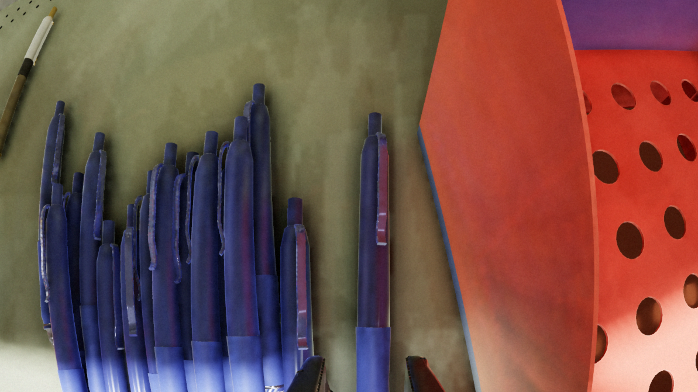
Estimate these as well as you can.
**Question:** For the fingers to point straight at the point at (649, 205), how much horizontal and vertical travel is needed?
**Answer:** Right: 9.0 cm, up: 3.8 cm.

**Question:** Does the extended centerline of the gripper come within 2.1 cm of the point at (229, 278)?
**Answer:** No.

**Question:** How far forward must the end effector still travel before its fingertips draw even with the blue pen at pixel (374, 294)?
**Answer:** 3.6 cm.

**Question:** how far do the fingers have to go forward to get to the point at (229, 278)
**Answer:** 3.4 cm.

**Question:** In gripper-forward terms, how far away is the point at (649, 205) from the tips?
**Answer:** 1.8 cm.

